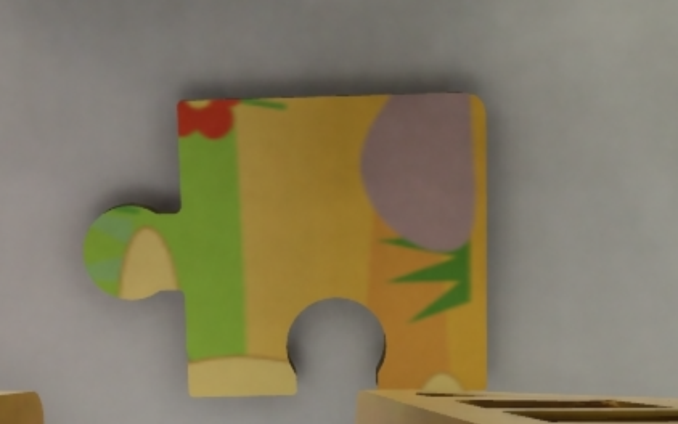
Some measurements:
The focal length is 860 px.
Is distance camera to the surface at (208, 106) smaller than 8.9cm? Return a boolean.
false

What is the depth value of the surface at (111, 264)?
approx. 12cm

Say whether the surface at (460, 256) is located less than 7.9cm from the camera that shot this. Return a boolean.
false

